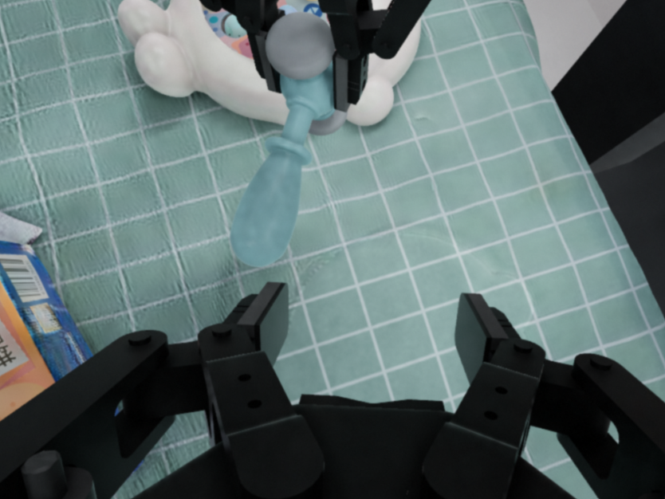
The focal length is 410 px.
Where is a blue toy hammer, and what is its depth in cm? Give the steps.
Location: (310, 101)
Edge pixels: (272, 262), (318, 16)
Size in the image = √((318 - 272)² + (262 - 16)²) = 250 px
Actual size ≈ 12.4 cm
Depth = focal length × actual size / size in the image = 410 × 12.4 / 250 = 20.3 cm
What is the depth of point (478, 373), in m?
0.089
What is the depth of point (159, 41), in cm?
32.7
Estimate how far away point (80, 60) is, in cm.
37.3
